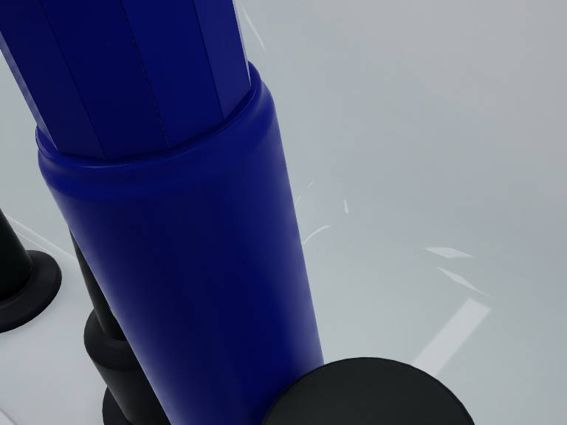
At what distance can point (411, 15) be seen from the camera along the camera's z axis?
82.3 centimetres

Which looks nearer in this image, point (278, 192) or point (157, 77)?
point (157, 77)

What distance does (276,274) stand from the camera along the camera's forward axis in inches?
4.78

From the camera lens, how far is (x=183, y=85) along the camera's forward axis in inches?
3.62

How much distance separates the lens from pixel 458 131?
0.841 m

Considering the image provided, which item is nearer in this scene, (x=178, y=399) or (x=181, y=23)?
(x=181, y=23)

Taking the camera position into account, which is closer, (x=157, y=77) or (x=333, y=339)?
(x=157, y=77)

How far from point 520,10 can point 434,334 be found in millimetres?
413

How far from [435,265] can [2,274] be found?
0.720 metres

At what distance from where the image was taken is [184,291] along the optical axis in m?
0.112

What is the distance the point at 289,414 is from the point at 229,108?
0.066 metres

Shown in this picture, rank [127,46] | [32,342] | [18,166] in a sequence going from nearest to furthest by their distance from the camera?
[127,46] → [32,342] → [18,166]

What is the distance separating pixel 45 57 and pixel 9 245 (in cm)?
20.3

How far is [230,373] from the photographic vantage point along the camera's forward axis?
0.129 metres

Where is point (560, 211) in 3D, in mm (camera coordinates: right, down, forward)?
(353, -1, 790)

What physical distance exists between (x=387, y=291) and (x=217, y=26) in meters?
0.812

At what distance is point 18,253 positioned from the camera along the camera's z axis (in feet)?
0.891

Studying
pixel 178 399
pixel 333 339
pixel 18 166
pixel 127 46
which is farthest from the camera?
pixel 333 339

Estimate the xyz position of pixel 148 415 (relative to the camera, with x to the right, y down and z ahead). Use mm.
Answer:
(-44, 66, 203)

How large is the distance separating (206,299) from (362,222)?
879 millimetres

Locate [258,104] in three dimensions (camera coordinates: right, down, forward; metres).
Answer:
(-0.004, -0.018, 0.106)

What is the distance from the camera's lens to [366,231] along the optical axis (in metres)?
0.971

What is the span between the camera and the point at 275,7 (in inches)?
37.93
